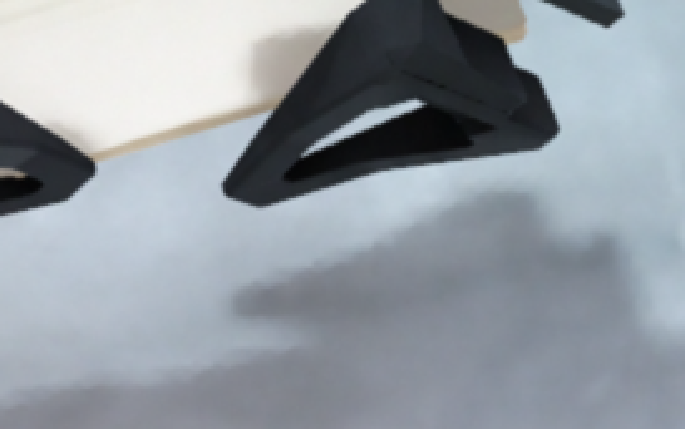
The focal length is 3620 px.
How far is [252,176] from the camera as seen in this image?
886 mm

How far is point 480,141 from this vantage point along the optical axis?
87.5 centimetres

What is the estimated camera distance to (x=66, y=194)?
0.889 meters

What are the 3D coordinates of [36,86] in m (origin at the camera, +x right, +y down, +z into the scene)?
(-0.076, -0.032, 0.895)

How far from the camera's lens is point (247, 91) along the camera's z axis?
89.3 centimetres

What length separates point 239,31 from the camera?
90.3 centimetres

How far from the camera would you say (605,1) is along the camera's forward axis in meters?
0.869

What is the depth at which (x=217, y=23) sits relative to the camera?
0.904 metres

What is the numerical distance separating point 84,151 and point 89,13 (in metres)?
0.042

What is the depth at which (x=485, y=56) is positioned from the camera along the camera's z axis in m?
0.858

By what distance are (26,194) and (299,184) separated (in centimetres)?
6.8

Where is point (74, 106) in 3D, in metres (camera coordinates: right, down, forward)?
(-0.066, -0.027, 0.891)

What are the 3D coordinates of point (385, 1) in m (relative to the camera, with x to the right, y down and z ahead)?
(0.010, -0.049, 0.838)

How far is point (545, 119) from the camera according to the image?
0.879 m
